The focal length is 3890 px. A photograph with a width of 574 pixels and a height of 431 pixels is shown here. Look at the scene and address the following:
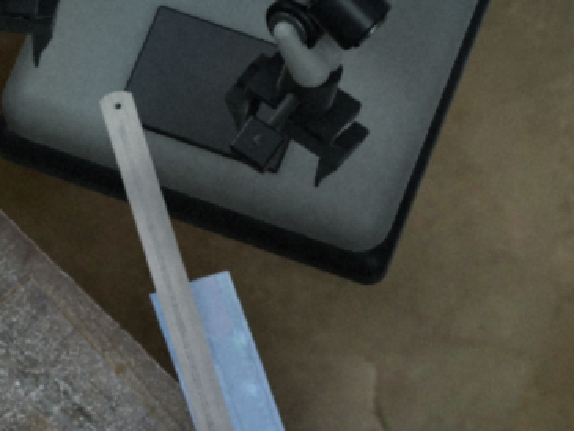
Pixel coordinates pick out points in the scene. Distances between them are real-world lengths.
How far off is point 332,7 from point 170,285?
35.0 centimetres

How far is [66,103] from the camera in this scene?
4.453 metres

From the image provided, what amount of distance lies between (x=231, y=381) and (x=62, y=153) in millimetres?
1066

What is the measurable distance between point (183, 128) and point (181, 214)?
132 mm

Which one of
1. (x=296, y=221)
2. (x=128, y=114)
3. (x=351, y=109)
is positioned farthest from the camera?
(x=296, y=221)

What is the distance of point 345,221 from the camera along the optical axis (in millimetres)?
4412

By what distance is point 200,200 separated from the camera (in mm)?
4504

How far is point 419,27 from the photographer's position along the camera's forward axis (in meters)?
4.487

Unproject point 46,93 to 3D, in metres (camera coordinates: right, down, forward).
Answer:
(-0.276, -0.140, 4.456)

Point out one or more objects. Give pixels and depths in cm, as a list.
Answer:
- long steel ruler [222, 430]: 348.5 cm
- long flat strip [250, 408]: 349.4 cm

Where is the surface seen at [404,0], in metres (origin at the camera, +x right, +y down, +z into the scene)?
(0.136, -0.248, 4.499)

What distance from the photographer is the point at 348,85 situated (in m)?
4.461

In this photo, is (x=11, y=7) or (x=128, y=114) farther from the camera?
(x=11, y=7)

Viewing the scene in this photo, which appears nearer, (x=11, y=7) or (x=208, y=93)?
(x=11, y=7)

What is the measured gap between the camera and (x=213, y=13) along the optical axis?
176.88 inches

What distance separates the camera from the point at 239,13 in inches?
176.88

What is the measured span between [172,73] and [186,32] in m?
0.053

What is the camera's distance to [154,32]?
447.6 cm
